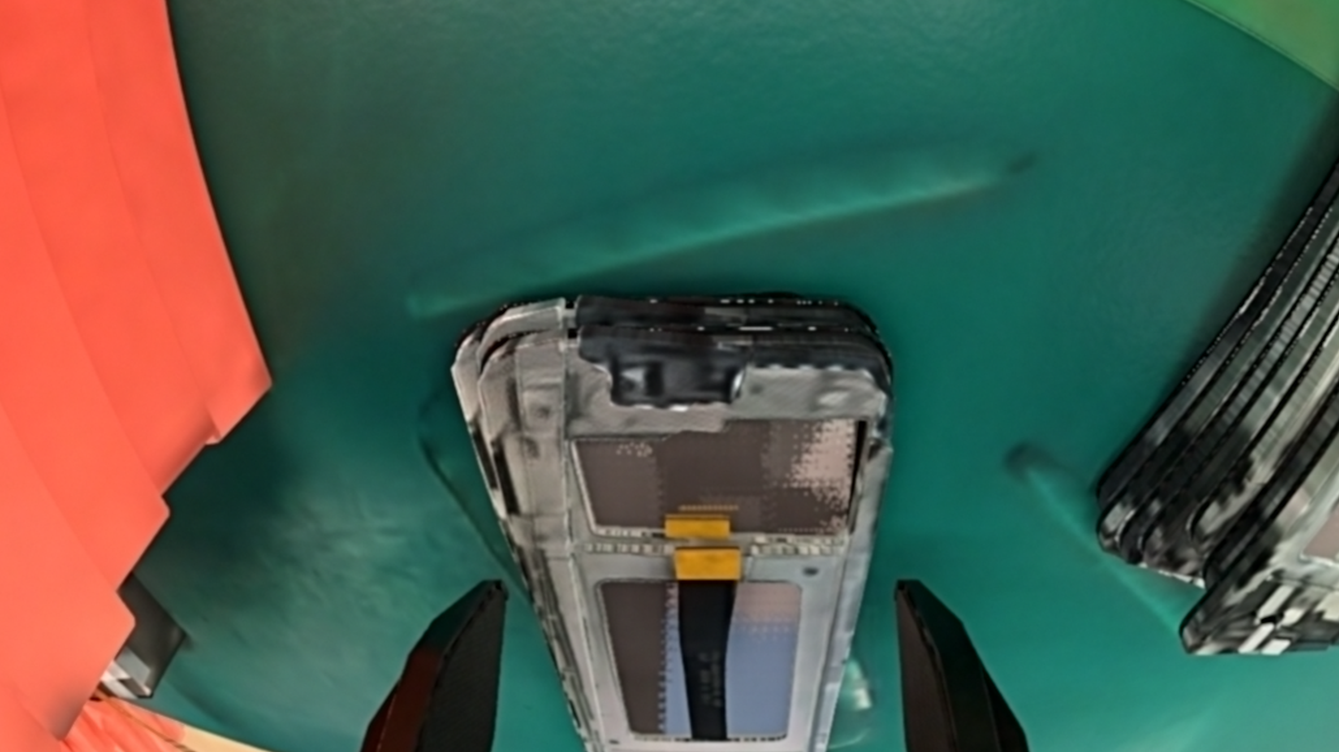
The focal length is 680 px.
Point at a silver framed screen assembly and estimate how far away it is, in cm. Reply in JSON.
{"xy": [718, 640], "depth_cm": 15.2}
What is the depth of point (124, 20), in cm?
6.5
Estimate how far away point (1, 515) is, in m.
0.048
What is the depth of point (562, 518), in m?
0.129
